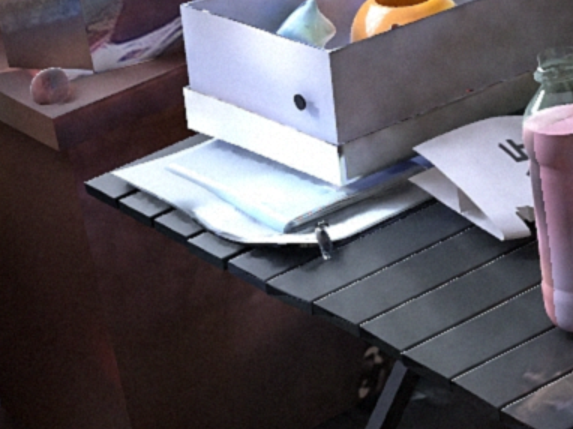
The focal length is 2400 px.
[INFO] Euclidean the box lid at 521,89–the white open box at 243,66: 0.24 m
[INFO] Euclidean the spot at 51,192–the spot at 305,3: 0.40 m
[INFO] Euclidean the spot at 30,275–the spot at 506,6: 0.70 m
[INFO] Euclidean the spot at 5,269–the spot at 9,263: 0.02 m
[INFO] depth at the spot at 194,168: 2.06 m
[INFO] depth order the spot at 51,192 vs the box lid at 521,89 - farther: the spot at 51,192
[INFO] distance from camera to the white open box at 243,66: 2.02 m
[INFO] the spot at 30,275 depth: 2.50 m
